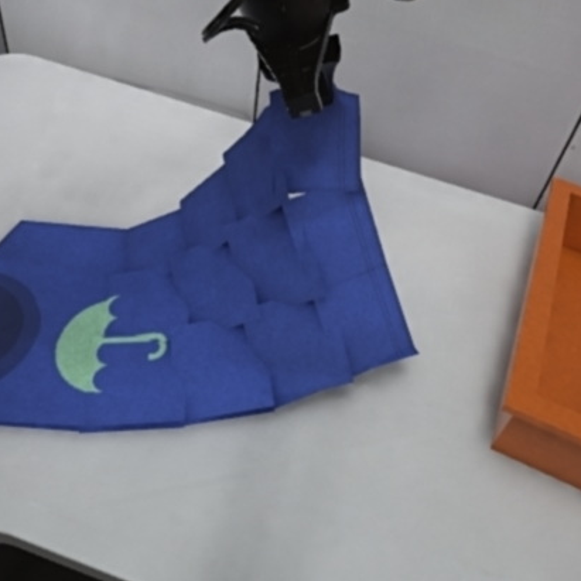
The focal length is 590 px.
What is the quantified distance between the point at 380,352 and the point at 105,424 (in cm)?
22.9

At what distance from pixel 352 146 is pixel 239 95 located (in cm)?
37.6

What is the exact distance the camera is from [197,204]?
22.33 inches

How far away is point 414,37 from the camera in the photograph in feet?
2.190

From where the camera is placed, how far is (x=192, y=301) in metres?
0.540

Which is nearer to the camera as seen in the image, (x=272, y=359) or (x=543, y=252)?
(x=272, y=359)

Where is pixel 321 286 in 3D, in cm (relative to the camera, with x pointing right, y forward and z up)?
(2.5, 48.4, 0.4)

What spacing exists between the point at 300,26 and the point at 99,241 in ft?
1.135

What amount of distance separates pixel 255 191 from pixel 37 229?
0.254 metres

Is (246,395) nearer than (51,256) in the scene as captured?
Yes

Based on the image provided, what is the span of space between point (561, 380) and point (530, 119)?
0.317 metres

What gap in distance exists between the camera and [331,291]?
19.52 inches

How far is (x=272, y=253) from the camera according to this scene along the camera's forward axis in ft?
1.640

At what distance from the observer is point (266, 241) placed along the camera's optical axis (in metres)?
0.500

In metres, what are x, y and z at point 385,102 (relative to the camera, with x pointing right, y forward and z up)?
(0.120, 0.735, 0.240)

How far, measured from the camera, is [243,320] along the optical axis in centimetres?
51.5

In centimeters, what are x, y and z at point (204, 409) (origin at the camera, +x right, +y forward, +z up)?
(-7.0, 49.5, -9.6)

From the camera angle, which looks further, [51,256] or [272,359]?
[51,256]

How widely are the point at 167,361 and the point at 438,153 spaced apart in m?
0.453

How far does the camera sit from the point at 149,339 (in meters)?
0.526

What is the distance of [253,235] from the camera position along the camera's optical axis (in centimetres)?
50.5
